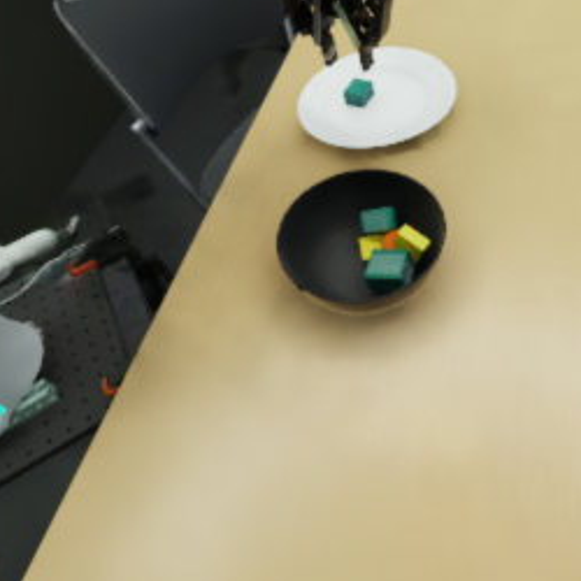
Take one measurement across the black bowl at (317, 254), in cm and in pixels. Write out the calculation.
Actual size ≈ 17.3 cm
Edge pixels: (277, 241), (443, 241)
Size in the image = 443 - 277 = 166 px
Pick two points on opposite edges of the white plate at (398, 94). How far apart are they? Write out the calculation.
Actual size ≈ 22.6 cm
Edge pixels: (298, 115), (455, 81)
Size in the image = sqrt((455 - 298)^2 + (115 - 81)^2) = 161 px
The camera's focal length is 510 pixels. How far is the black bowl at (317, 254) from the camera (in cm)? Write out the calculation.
Depth = focal length * actual size / size in the image = 510 * 17.3 / 166 = 53.2 cm
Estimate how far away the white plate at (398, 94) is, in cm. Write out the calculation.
Depth = focal length * actual size / size in the image = 510 * 22.6 / 161 = 71.6 cm
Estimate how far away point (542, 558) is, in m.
0.369
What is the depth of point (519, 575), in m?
0.366
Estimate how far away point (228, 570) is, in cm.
40.7
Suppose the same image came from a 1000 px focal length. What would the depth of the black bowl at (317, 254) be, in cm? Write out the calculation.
Depth = focal length * actual size / size in the image = 1000 * 17.3 / 166 = 104.2 cm
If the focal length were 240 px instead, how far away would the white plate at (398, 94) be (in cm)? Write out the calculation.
Depth = focal length * actual size / size in the image = 240 * 22.6 / 161 = 33.7 cm
